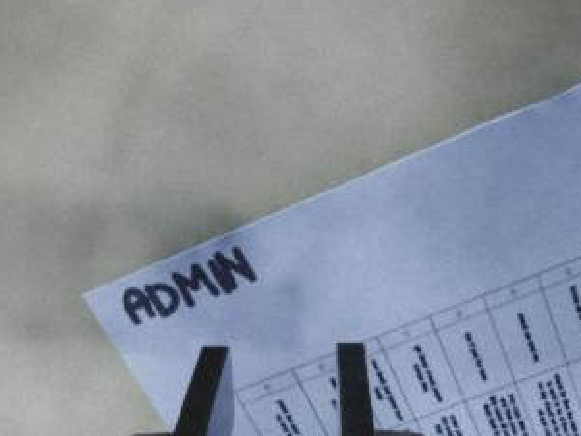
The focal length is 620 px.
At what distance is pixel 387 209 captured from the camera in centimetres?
16.1

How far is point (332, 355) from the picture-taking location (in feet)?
0.582

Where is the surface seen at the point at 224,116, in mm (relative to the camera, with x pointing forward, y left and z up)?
(155, 16, 25)

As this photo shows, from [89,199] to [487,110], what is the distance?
10.5 centimetres

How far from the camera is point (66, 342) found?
17.8 cm

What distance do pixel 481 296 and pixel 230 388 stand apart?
0.074 meters

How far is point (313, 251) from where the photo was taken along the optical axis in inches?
6.53

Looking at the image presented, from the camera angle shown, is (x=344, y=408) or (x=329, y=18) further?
(x=329, y=18)

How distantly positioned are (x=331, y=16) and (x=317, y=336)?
0.087 meters

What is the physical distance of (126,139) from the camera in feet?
0.515

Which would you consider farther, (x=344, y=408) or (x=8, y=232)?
(x=8, y=232)

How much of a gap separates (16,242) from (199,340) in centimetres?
5.6

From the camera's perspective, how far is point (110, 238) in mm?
166

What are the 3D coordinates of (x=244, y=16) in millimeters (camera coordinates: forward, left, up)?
(146, 11, 48)

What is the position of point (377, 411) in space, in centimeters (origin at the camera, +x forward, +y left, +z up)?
(18.4, -2.6, -5.9)

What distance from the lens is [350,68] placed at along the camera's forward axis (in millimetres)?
150

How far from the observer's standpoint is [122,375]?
182 millimetres

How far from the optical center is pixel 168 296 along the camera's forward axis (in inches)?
6.72

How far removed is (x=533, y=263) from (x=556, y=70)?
0.052 meters

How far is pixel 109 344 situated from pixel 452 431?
4.18 inches
